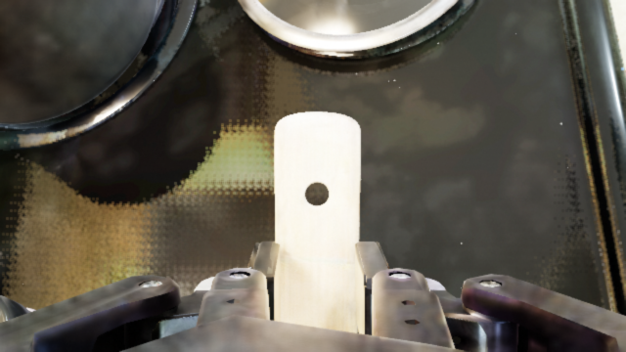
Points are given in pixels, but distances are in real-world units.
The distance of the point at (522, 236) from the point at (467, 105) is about 8.7 cm.
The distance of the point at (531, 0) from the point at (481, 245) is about 16.5 cm.
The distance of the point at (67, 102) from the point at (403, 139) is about 21.4 cm.
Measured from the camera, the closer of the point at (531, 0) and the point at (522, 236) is the point at (522, 236).
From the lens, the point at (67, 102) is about 39.8 cm away.
